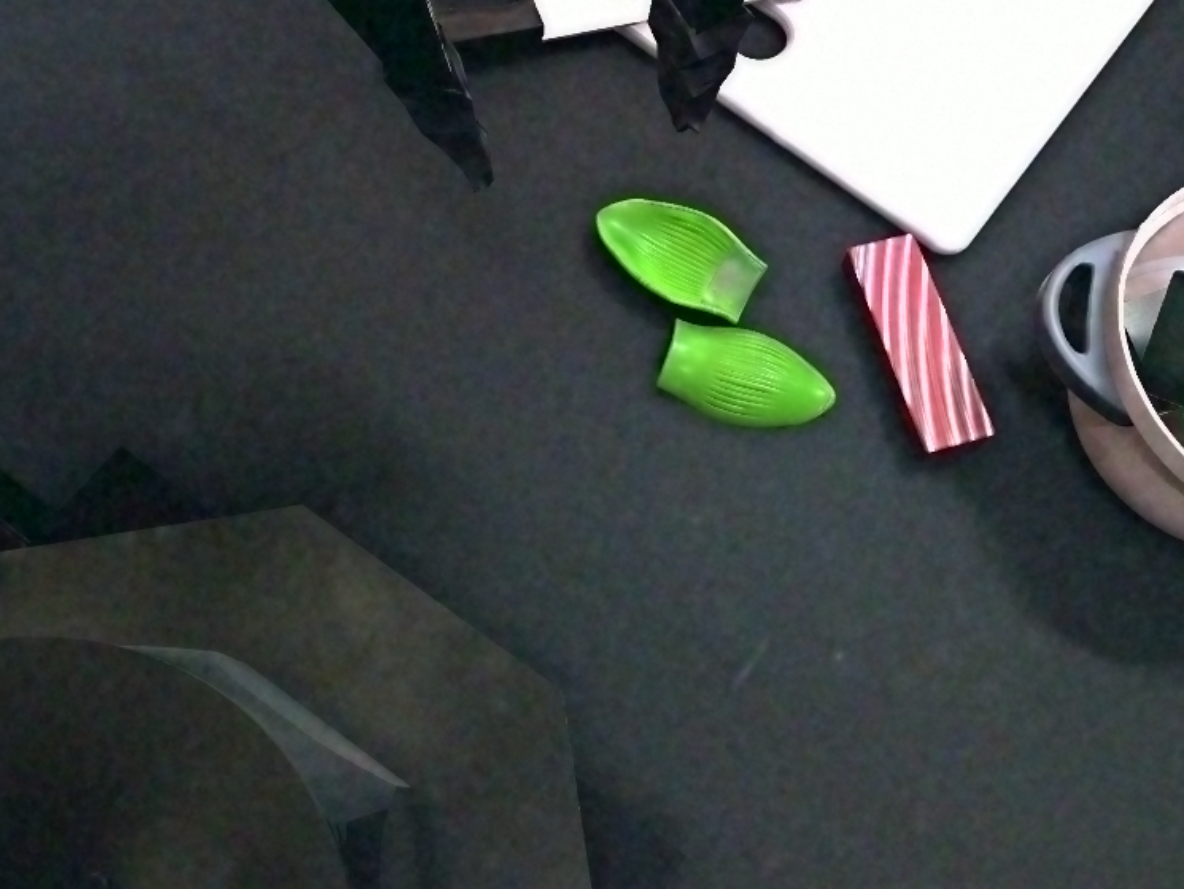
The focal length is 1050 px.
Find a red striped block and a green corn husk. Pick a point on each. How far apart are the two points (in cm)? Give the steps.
Red striped block: pixel (943, 392), depth ≈ 33.9 cm
Green corn husk: pixel (696, 253), depth ≈ 35.7 cm
Gap in the image plane ≈ 9.3 cm
Depth gap = 35.7 - 33.9 = 1.8 cm
Straight-line distance = √(gap in the image plane² + depth gap²) = √(9.3² + 1.8²) = 9.5 cm
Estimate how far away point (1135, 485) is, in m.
0.32
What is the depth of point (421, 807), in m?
0.25
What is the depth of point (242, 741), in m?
0.19
